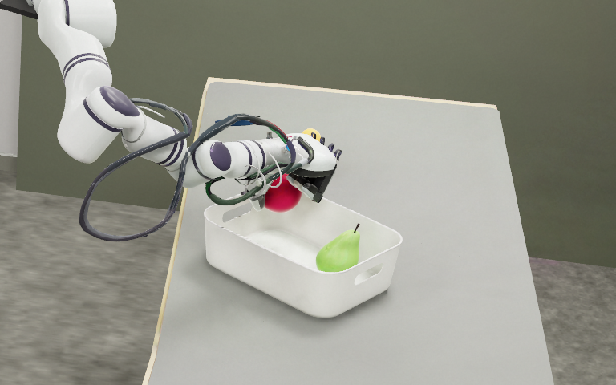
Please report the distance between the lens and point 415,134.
3.42 m.
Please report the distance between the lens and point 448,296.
2.84 m.
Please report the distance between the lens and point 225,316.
2.71 m.
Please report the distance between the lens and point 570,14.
4.35 m.
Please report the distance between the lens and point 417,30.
4.40 m.
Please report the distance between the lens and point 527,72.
4.43 m.
